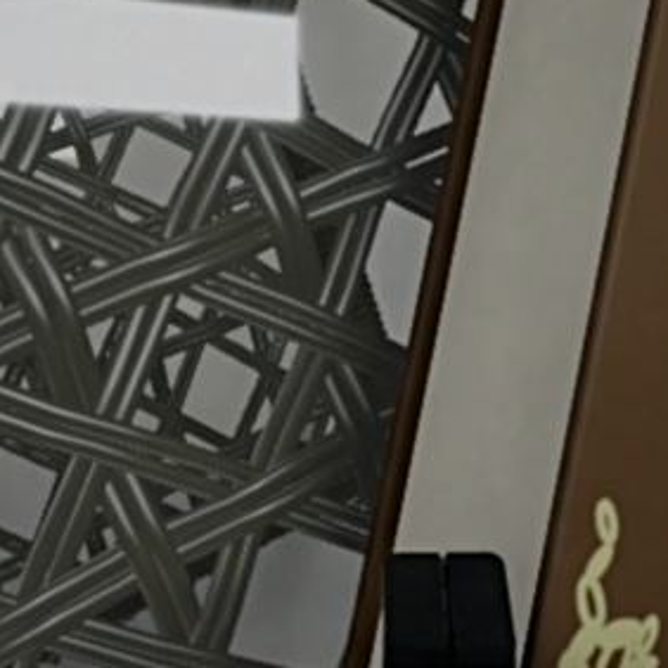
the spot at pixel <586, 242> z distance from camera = 17.3 cm
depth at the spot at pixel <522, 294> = 18.3 cm
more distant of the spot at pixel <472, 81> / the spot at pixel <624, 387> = The spot at pixel <472, 81>
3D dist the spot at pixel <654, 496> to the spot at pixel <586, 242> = 3.7 cm
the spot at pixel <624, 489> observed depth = 16.4 cm
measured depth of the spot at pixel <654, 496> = 16.7 cm
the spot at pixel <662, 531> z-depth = 16.8 cm
